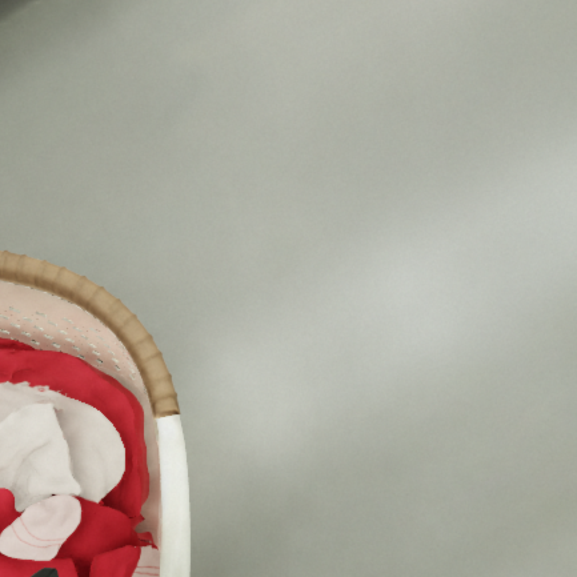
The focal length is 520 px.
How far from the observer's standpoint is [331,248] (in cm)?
36.7

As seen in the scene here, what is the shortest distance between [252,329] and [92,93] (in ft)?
0.619

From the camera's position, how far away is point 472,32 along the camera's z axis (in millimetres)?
417

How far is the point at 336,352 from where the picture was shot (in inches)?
13.75

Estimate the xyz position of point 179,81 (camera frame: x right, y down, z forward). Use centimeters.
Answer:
(-7.9, -12.5, 38.3)

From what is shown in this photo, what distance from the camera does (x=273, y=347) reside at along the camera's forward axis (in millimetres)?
344

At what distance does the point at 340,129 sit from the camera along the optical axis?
38.9 cm

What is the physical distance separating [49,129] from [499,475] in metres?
0.372

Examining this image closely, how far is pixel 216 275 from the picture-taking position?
0.352m

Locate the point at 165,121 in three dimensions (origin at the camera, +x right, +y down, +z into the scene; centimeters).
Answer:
(-8.7, -10.1, 37.4)

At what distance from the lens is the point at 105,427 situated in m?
0.268

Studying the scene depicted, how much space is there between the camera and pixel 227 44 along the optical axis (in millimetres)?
393

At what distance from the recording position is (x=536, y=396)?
0.360m

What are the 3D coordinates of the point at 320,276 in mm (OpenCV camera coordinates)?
(16, 0, 361)
